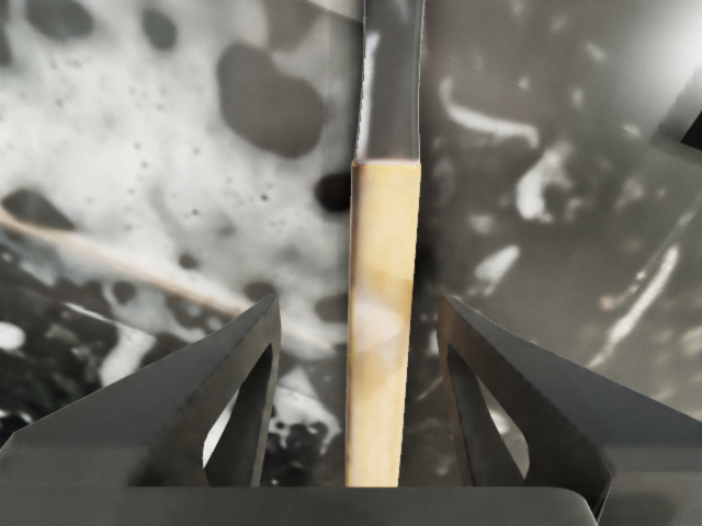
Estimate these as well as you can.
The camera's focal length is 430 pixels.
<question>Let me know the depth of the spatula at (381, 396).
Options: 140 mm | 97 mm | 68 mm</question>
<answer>140 mm</answer>
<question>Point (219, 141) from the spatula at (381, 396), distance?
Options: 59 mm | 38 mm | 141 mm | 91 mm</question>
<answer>91 mm</answer>
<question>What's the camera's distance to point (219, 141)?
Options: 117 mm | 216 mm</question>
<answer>117 mm</answer>
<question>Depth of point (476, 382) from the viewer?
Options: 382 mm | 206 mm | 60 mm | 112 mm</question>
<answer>112 mm</answer>
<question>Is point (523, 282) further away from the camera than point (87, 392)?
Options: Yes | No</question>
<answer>No</answer>
